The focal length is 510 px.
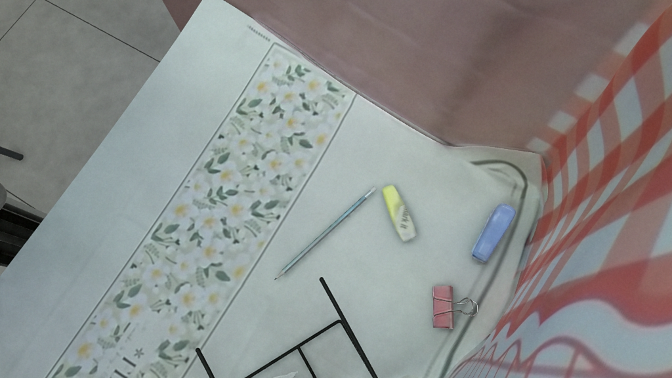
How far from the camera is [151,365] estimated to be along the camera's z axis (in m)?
0.684

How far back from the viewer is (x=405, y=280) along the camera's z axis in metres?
0.698

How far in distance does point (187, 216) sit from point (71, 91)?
3.911ft

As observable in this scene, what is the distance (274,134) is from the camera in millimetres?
767

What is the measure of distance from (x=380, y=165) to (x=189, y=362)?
377 millimetres

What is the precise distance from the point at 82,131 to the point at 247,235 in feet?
3.787

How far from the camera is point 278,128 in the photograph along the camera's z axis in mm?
769

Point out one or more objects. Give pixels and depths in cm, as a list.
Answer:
- black wire display rack [350, 334]: 42.4 cm
- yellow highlighter [403, 215]: 71.2 cm
- pink binder clip [441, 294]: 68.0 cm
- blue stapler [496, 227]: 66.3 cm
- writing utensil [327, 232]: 71.7 cm

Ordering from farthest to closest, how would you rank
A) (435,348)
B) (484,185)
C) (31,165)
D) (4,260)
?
1. (31,165)
2. (4,260)
3. (484,185)
4. (435,348)

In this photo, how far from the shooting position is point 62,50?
5.662 feet

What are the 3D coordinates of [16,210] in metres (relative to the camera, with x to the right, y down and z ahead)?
(-0.534, 0.037, 0.853)

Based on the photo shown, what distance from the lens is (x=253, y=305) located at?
0.700 metres

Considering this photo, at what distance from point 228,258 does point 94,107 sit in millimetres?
1179

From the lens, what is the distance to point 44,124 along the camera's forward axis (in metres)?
1.643

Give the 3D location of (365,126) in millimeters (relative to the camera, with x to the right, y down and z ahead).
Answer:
(44, -93, 759)

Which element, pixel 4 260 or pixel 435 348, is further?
pixel 4 260

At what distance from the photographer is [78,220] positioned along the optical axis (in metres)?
0.751

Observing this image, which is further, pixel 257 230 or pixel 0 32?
pixel 0 32
